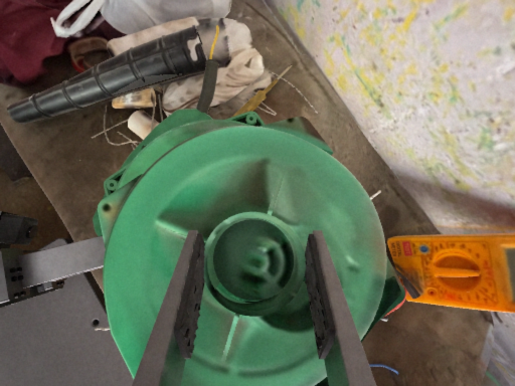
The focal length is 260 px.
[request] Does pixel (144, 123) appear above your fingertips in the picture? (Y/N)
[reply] Y
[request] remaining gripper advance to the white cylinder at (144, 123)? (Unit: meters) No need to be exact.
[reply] around 0.20 meters
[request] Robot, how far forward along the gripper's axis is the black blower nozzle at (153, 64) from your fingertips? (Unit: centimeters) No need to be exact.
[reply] around 20 centimeters
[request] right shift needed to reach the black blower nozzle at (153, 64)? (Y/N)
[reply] N
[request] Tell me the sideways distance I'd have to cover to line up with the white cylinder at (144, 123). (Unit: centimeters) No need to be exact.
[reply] left by 13 centimeters
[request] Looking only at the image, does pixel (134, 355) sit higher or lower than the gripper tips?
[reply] lower
